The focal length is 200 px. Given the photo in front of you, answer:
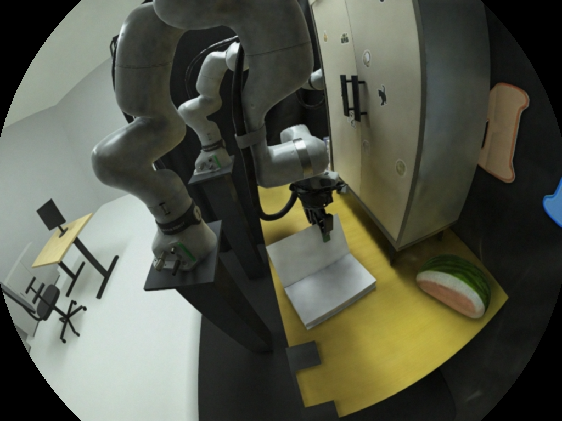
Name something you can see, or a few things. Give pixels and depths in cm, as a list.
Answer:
- halved watermelon [454, 282]: 38.9 cm
- open book [333, 278]: 60.8 cm

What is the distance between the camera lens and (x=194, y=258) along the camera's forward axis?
49.3 cm

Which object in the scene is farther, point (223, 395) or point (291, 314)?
point (223, 395)

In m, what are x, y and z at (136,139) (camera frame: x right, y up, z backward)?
(-0.282, 0.139, -0.304)

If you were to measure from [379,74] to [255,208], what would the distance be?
0.467 meters

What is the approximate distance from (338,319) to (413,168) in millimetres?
468

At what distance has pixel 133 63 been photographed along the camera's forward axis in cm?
18.5

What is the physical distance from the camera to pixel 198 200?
148.2 centimetres

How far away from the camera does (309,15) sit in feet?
2.606

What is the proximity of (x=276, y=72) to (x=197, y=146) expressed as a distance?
1160mm

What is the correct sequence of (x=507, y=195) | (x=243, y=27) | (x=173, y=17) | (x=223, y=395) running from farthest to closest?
(x=223, y=395), (x=507, y=195), (x=243, y=27), (x=173, y=17)

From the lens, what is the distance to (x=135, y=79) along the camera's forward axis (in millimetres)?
209

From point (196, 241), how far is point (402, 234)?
1.860ft

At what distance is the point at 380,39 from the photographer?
0.305 m

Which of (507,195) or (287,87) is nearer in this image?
(287,87)

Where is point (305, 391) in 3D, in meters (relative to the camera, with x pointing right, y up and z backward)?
(0.064, -0.473, -0.367)

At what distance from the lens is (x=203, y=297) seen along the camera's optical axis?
0.581 metres

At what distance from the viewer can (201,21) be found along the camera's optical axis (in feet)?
0.484
